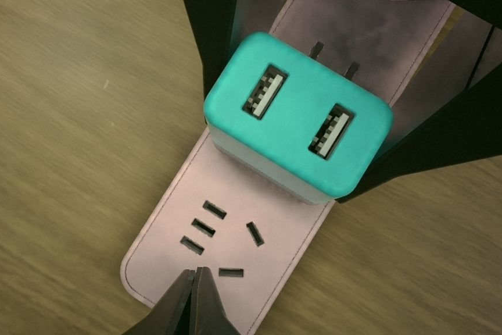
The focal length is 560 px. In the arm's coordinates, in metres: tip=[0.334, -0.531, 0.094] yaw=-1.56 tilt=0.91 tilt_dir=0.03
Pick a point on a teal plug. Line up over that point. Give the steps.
Teal plug: at (310, 127)
Where the gripper would land: (201, 255)
Offset right in the image ~ 0.027 m
Offset up in the image ~ 0.032 m
Image right, in the arm's axes = (cos(yaw), sin(yaw)) = (cos(-1.56), sin(-1.56)) = (0.011, -1.000)
Image up, in the arm's axes = (-sin(yaw), cos(yaw)) = (1.000, 0.011)
Move = offset right * image right + offset up * image up = 0.027 * (0.011, -1.000) + 0.032 * (1.000, 0.011) = (0.032, -0.027) m
Goal = tip + move = (0.334, -0.531) + (0.032, -0.027) = (0.366, -0.558) m
Distance to move = sqrt(0.032**2 + (-0.027)**2) = 0.042 m
Already lined up (within 0.02 m)? 0.042 >= 0.02, so no
